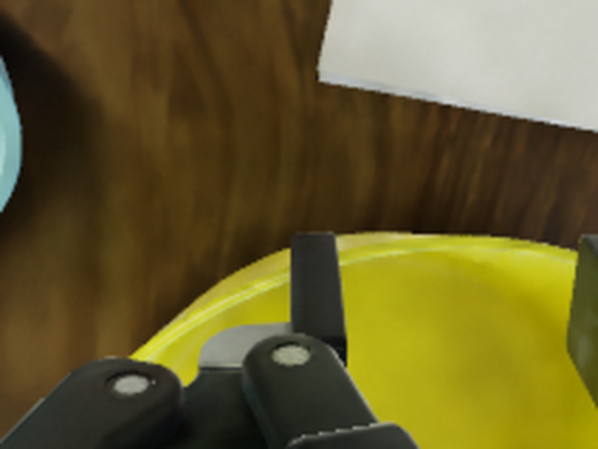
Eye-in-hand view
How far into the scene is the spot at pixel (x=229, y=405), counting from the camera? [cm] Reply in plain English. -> In this image, the depth of the spot at pixel (x=229, y=405) is roughly 12.2 cm.
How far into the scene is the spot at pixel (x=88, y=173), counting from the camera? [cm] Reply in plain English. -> In this image, the depth of the spot at pixel (x=88, y=173) is roughly 24.6 cm.
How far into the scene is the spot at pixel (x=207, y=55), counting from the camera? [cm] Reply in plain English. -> In this image, the depth of the spot at pixel (x=207, y=55) is roughly 23.9 cm.
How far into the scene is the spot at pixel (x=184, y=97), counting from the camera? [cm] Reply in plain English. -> In this image, the depth of the spot at pixel (x=184, y=97) is roughly 24.2 cm.
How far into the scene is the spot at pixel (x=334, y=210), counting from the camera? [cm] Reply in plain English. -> In this image, the depth of the spot at pixel (x=334, y=210) is roughly 26.1 cm.
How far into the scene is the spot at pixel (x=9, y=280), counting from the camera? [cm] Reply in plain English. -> In this image, the depth of the spot at pixel (x=9, y=280) is roughly 25.4 cm.
